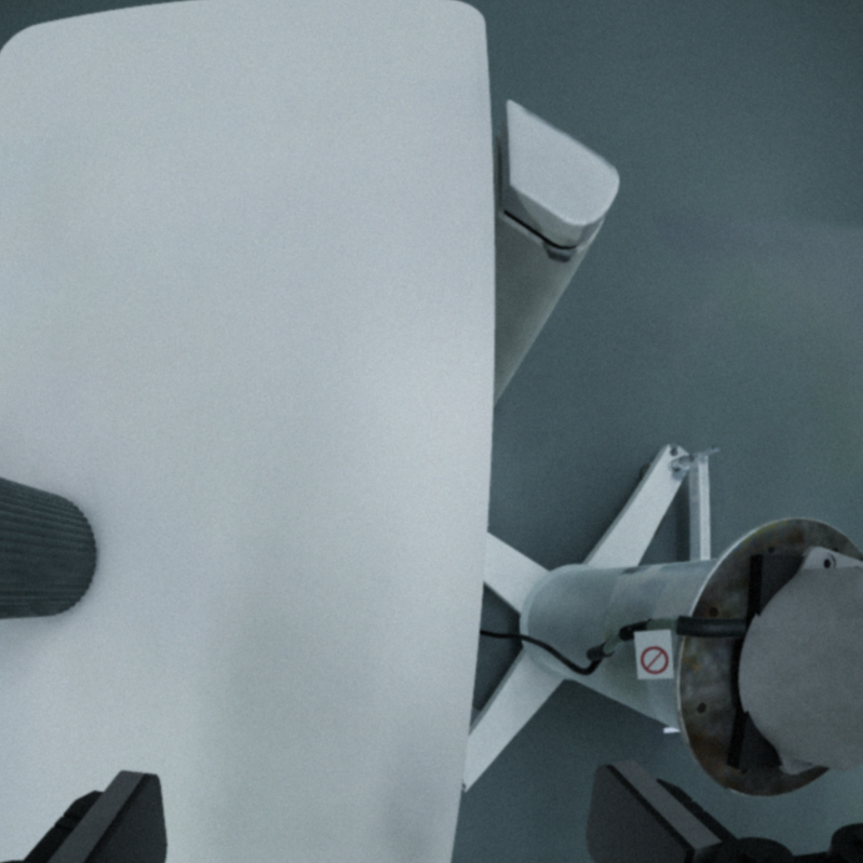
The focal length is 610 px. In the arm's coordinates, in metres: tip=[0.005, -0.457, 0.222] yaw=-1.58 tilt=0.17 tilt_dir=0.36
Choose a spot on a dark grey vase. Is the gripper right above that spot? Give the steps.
Dark grey vase: pixel (29, 558)
Going straight down, the gripper lands at: (381, 647)
Error right in the picture ≈ -0.210 m
Error up in the picture ≈ 0.052 m
Picture right, in the arm's axes = (cos(yaw), sin(yaw)) = (cos(-1.58), sin(-1.58)) = (-0.009, -1.000)
Picture up, in the arm's axes = (-sin(yaw), cos(yaw)) = (1.000, -0.009)
Move = error right × picture right + error up × picture up = -0.210 × (-0.009, -1.000) + 0.052 × (1.000, -0.009) = (0.054, 0.210) m
Target = tip + move = (0.005, -0.457) + (0.054, 0.210) = (0.059, -0.247) m
Length of the move = √(0.054² + 0.210²) = 0.217 m
Lined up (within 0.02 m)? 0.217 ≥ 0.02, so no
